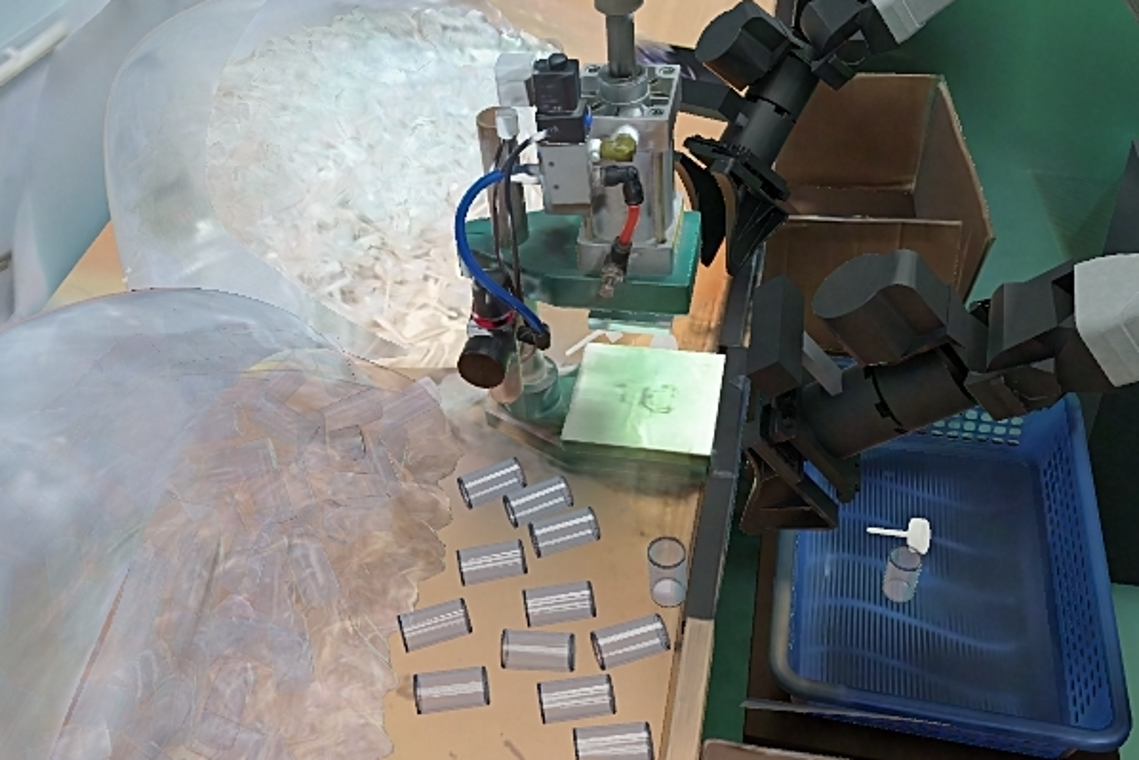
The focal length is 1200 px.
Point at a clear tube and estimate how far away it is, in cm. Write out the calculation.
Pixel: (642, 640)
Opposite edges: (594, 652), (666, 630)
Size in the image = sqrt((666 - 594)^2 + (652 - 630)^2) = 75 px
True size ≈ 6.2 cm
Distance = focal length * true size / size in the image = 1200 * 6.2 / 75 = 99.2 cm
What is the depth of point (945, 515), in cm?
124.1
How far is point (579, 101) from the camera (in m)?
0.845
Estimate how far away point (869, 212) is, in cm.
169.9
